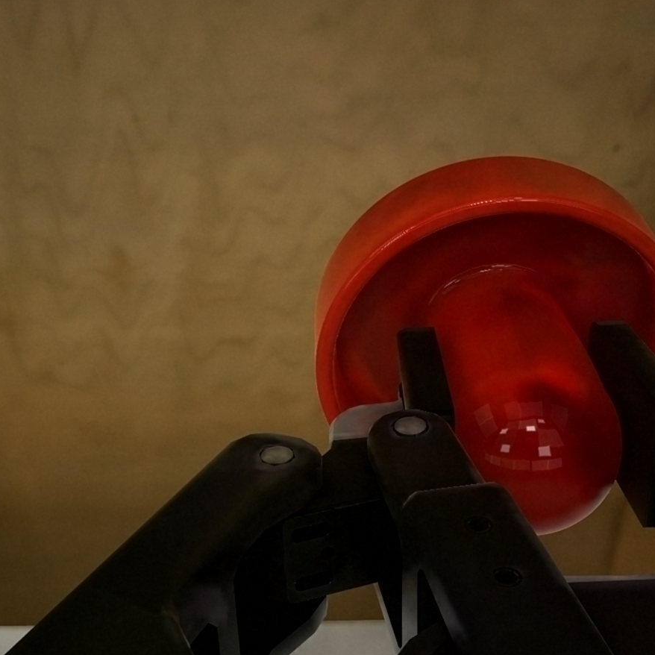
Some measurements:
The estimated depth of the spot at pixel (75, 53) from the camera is 0.285 metres.
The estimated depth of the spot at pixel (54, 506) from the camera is 0.420 metres.
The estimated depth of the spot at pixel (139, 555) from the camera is 0.100 metres.
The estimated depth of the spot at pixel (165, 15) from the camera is 0.277 metres.
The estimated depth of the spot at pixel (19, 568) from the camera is 0.450 metres.
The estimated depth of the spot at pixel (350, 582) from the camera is 0.123 metres.
